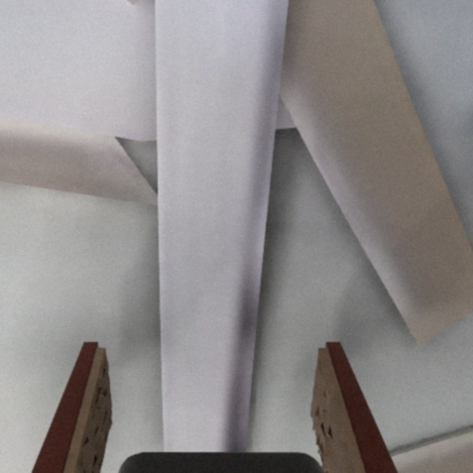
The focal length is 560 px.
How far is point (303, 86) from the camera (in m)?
0.120
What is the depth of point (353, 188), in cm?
13.1
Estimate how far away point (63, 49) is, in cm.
11.8
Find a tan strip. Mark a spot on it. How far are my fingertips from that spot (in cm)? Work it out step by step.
Where the fingertips would meet: at (211, 380), depth ≈ 14.4 cm
Tan strip: at (350, 60), depth ≈ 11.9 cm
Ahead = object depth − fingertip depth = 11.9 − 14.4 = -2.5 cm
Right of the fingertips ≈ 2.9 cm
Down from the fingertips ≈ -7.4 cm
Total distance = √(ahead² + right² + down²) = √((-2.5)² + 2.9² + (-7.4)²) = 8.3 cm
